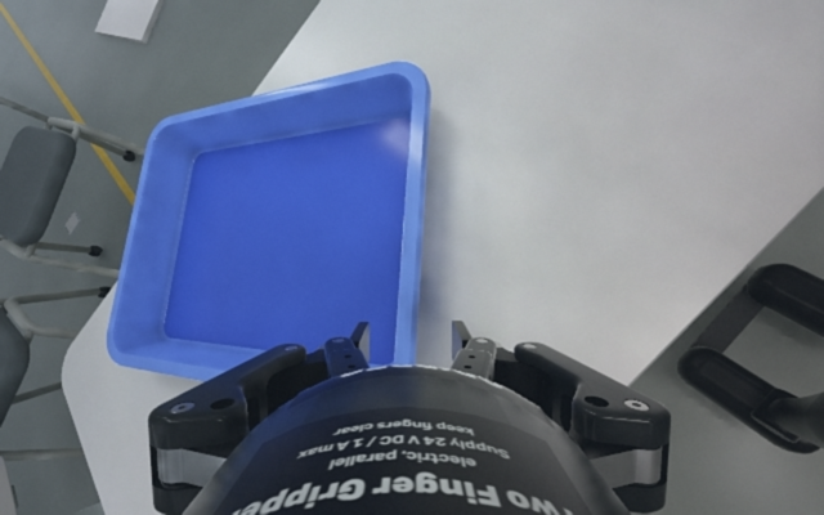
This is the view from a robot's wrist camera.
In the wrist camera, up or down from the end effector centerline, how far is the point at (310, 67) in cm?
up by 25.2 cm
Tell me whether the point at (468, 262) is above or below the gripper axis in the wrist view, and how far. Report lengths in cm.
up by 3.4 cm
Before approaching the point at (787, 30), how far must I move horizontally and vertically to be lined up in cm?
right by 25.9 cm; up by 19.8 cm
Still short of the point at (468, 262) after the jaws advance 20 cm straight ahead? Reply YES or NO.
NO
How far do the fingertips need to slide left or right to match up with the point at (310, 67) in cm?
left by 11.9 cm
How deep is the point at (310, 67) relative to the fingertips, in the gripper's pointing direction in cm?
22.6 cm
